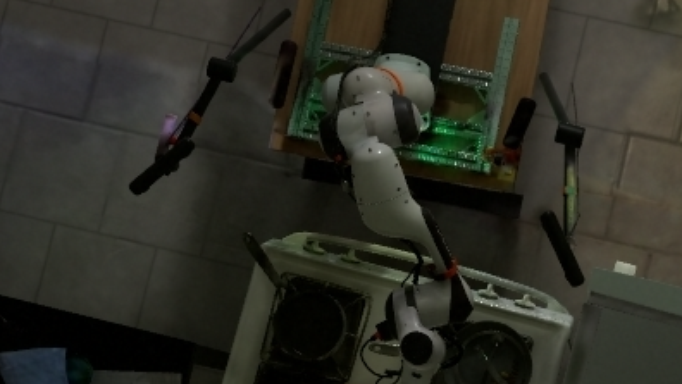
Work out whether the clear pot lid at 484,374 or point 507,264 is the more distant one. point 507,264
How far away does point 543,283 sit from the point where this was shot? 17.9 ft
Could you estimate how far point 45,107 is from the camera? 18.7 ft
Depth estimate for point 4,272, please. 18.6 ft
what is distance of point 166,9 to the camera 18.7 ft
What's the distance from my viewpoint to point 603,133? 18.0 ft
